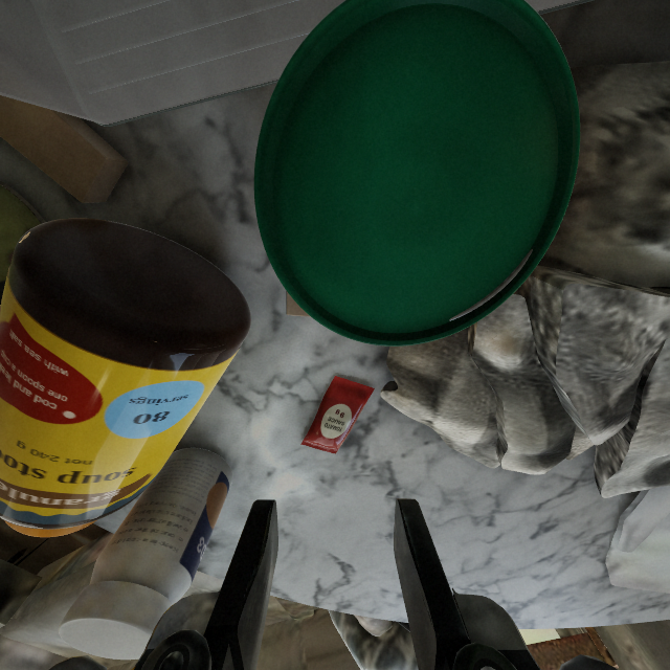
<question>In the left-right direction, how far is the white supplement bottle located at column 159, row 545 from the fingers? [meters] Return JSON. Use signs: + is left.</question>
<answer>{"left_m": 0.094}</answer>
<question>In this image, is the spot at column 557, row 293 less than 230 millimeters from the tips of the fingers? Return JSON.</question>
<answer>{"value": true}</answer>
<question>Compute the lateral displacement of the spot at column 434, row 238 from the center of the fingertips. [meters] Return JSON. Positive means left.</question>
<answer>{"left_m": -0.029}</answer>
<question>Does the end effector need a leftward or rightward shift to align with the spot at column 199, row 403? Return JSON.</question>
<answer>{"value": "left"}</answer>
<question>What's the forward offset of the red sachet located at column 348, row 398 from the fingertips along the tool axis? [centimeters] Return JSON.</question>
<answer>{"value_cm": 9.1}</answer>
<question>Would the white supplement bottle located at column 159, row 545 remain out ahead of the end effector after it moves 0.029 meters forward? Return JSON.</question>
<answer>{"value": true}</answer>
